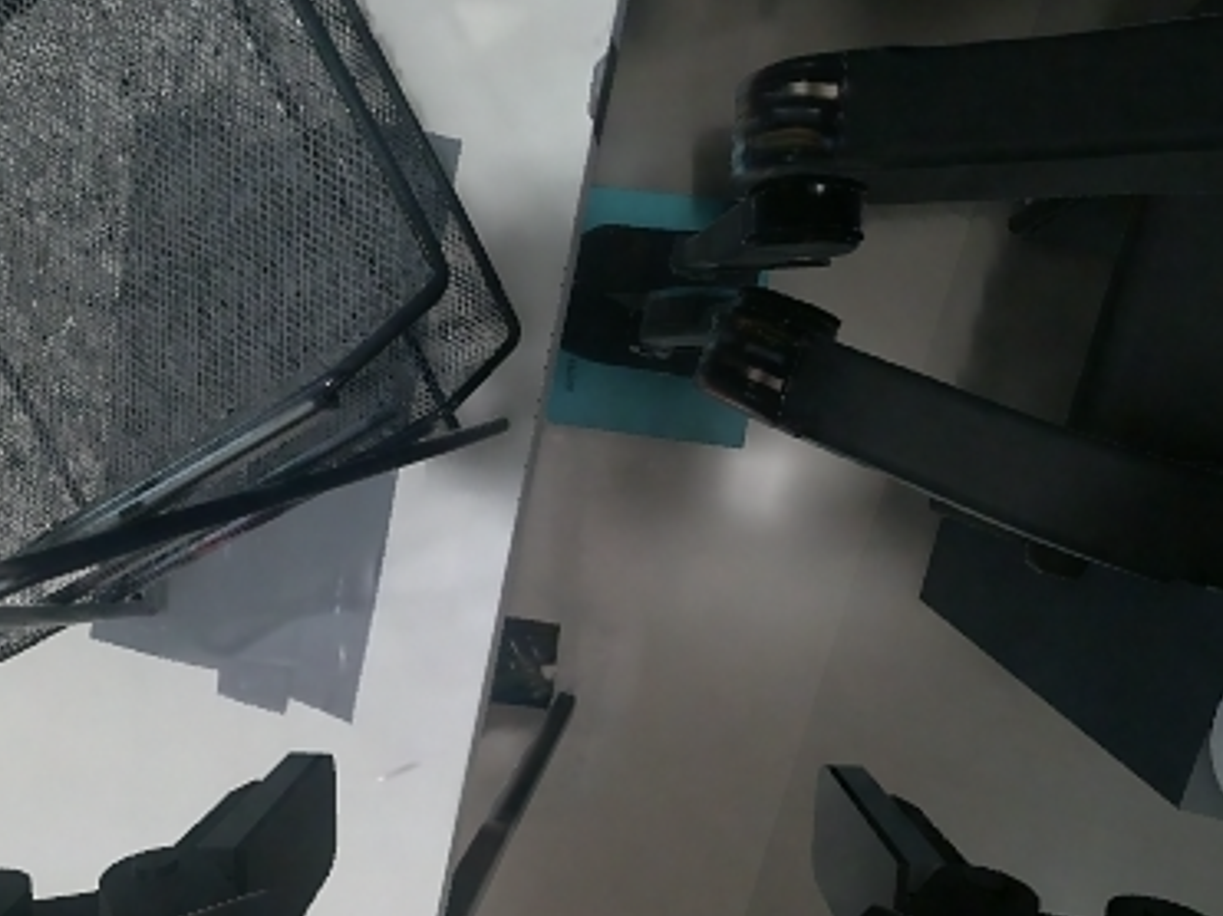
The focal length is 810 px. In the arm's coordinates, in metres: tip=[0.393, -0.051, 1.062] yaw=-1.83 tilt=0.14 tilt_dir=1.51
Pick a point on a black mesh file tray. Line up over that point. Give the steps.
Black mesh file tray: pixel (153, 535)
Spot straight below the gripper: (689, 473)
Error right in the picture ≈ -0.164 m
Error up in the picture ≈ 0.027 m, ignoring height (the point only appears below the landing spot because of the viewpoint)
Picture right, in the arm's axes = (cos(yaw), sin(yaw)) = (cos(-1.83), sin(-1.83)) = (-0.256, -0.967)
Picture up, in the arm's axes = (-sin(yaw), cos(yaw)) = (0.967, -0.256)
Move = error right × picture right + error up × picture up = -0.164 × (-0.256, -0.967) + 0.027 × (0.967, -0.256) = (0.068, 0.152) m
Goal = tip + move = (0.393, -0.051) + (0.068, 0.152) = (0.461, 0.101) m
Distance to move = √(0.068² + 0.152²) = 0.167 m
Lined up to begin with (within 0.02 m)? 0.167 ≥ 0.02, so no
